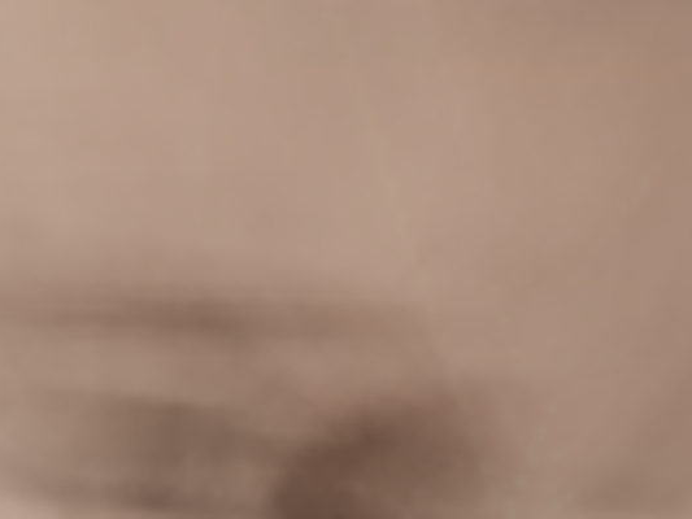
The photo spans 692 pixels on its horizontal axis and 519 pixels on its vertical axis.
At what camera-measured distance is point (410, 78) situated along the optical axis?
0.095 metres

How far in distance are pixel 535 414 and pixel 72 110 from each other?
7.1cm

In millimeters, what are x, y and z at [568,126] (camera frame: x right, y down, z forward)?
(22, -13, 99)

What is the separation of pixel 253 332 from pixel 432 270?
24 mm

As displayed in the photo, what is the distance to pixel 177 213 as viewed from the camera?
108 millimetres

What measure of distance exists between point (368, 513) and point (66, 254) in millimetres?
63

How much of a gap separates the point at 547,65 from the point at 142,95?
0.040 metres

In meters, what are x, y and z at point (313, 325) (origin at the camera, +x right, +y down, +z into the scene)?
(-0.004, 0.008, 0.119)

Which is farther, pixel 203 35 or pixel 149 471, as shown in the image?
pixel 149 471

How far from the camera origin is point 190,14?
0.091 m

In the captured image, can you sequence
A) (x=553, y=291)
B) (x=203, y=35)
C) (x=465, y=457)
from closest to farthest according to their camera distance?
1. (x=203, y=35)
2. (x=553, y=291)
3. (x=465, y=457)

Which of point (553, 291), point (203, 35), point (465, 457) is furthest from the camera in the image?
point (465, 457)

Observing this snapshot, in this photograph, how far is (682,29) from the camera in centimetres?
9.1

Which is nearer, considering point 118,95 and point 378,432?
point 118,95

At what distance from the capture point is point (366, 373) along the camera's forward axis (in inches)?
4.92

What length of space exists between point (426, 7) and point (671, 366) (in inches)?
2.35

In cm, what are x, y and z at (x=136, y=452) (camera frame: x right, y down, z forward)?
(-2.9, 2.7, 13.7)

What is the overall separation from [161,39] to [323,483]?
7.4cm

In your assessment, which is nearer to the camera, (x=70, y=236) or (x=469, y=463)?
(x=70, y=236)

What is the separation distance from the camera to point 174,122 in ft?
0.326

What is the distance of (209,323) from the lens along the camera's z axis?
0.119 metres

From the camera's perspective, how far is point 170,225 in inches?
4.28

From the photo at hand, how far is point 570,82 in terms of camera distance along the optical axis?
95 mm
